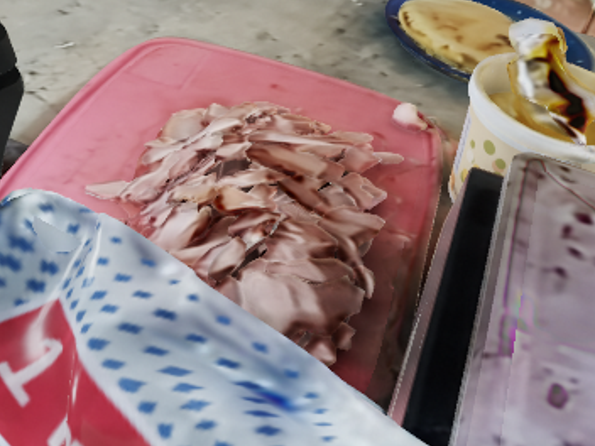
| true distance the ham strip at (x=305, y=266) to pixel (x=227, y=357) | 25.5 cm |
| depth at the ham strip at (x=305, y=266) | 46.0 cm |
| camera depth of pixel (x=384, y=127) | 62.1 cm |
| pixel (x=301, y=325) distance to camera | 43.3 cm |
| camera depth of pixel (x=421, y=179) | 58.0 cm |
| closer one (pixel (x=262, y=130), pixel (x=227, y=357)) | pixel (x=227, y=357) |
| true distance pixel (x=301, y=325) to pixel (x=384, y=127) | 23.3 cm |
| Euclidean pixel (x=497, y=161)–pixel (x=217, y=215) | 18.0 cm |
